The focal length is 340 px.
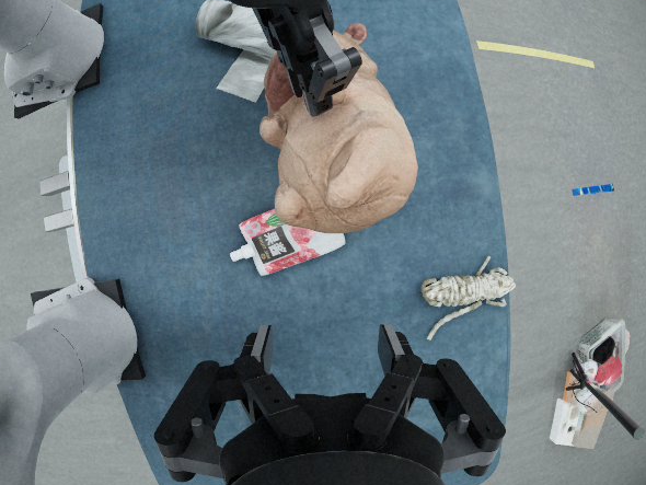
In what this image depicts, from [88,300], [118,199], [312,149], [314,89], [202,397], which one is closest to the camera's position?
[202,397]

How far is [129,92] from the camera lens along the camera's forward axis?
45.3 cm

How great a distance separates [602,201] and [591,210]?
10.8cm

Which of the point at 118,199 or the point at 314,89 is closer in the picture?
the point at 314,89

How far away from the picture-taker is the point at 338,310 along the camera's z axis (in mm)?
508

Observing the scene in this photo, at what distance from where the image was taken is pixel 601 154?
51.91 inches

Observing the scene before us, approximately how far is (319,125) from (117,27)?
0.47 m

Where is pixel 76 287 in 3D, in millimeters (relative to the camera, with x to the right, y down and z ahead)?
(-401, 72, 453)

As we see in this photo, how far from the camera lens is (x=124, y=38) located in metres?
0.44

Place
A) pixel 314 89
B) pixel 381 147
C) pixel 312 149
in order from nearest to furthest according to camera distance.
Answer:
1. pixel 314 89
2. pixel 381 147
3. pixel 312 149

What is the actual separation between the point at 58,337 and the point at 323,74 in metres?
0.41

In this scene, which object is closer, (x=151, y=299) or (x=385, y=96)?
(x=385, y=96)

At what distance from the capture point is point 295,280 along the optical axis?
49.9 centimetres

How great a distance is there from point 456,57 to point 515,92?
1.05 m

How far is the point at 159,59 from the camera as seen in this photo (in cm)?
45.3

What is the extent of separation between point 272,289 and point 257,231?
9.0 cm

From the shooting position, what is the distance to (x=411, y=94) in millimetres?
489

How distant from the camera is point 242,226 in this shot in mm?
475

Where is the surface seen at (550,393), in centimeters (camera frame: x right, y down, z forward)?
(120.0, 78.9, 140.4)

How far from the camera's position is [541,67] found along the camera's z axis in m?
1.26

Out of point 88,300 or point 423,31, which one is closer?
point 88,300

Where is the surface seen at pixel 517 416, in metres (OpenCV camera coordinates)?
(0.997, 0.883, 1.396)

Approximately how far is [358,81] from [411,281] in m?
0.32
